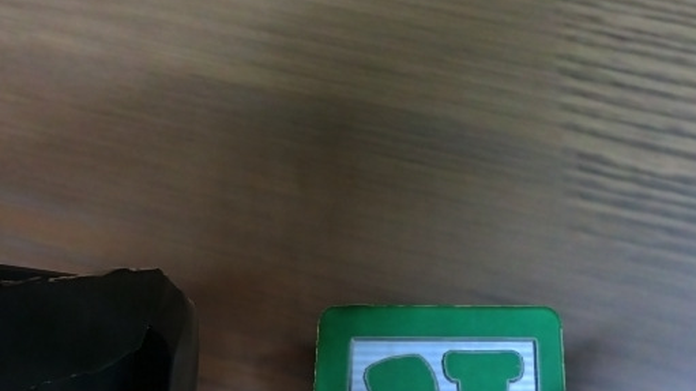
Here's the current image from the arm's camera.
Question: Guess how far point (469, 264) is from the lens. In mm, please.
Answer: 132 mm

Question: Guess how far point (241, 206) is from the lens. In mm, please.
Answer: 136 mm

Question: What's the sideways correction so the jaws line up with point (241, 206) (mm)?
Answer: left 35 mm

